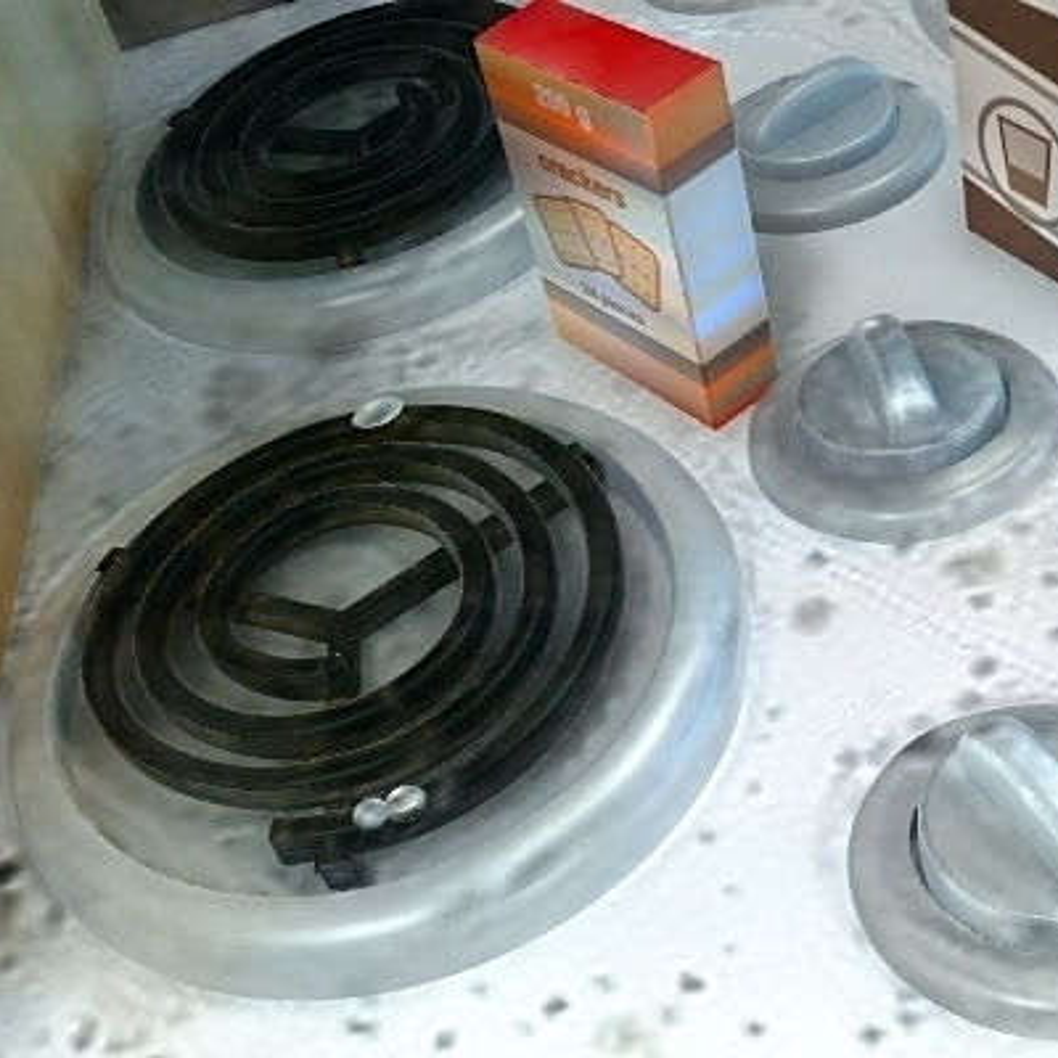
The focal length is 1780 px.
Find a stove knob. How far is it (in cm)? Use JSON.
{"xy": [937, 398], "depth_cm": 31.2}
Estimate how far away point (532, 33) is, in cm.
32.4
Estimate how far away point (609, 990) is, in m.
0.264
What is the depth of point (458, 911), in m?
0.269
